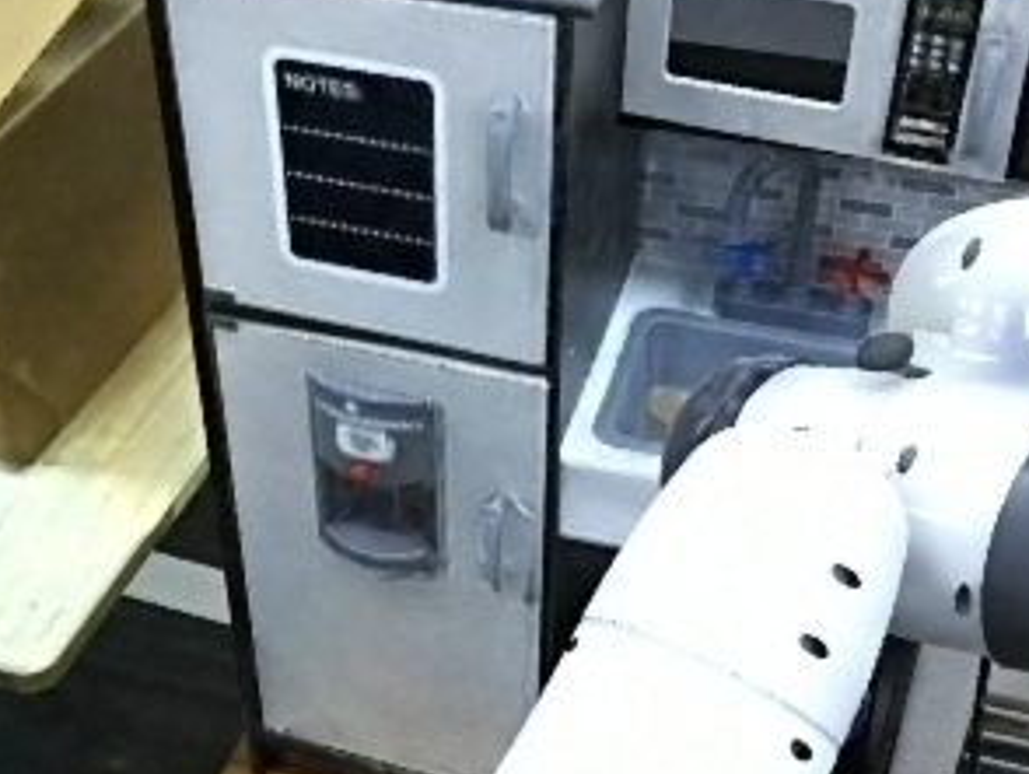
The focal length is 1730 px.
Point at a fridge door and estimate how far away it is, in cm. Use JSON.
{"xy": [355, 544], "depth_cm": 145.6}
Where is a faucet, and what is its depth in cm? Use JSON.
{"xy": [754, 180], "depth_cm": 132.5}
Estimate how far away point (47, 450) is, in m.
1.62
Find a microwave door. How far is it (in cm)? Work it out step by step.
Position in the image: (722, 12)
Opposite edges: (626, 22), (1021, 81)
Span in pixels = √((1021 − 626)² + (81 − 22)²) = 399 px
Physical span ≈ 27.7 cm
Distance = focal length × physical span ÷ span in pixels = 1730 × 27.7 ÷ 399 = 120.1 cm
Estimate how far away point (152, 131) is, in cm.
165.9
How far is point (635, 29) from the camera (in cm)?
126.2
